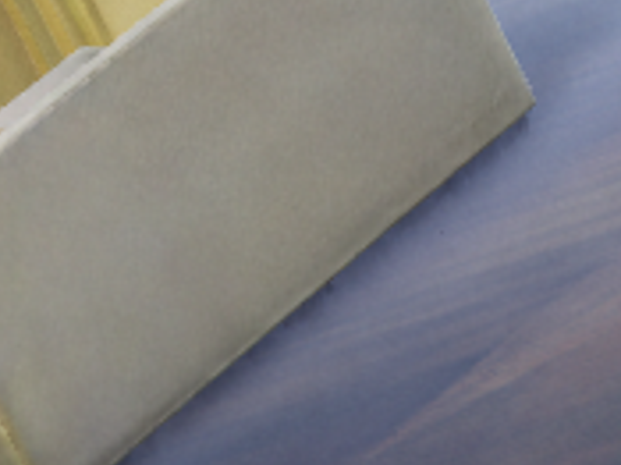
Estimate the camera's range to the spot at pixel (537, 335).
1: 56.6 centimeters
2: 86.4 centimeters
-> 2: 86.4 centimeters
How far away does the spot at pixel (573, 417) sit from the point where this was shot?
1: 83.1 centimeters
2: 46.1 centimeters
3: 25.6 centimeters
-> 1: 83.1 centimeters
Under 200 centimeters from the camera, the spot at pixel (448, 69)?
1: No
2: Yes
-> 2: Yes
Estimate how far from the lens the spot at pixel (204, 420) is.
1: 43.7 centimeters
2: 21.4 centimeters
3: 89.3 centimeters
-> 3: 89.3 centimeters
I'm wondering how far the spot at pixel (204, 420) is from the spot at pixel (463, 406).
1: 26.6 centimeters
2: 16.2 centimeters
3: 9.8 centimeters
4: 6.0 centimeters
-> 4: 6.0 centimeters
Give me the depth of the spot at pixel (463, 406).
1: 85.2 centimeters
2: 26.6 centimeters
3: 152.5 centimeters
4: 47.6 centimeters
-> 1: 85.2 centimeters
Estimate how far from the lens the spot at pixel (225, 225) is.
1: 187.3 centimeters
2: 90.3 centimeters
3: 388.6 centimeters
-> 2: 90.3 centimeters
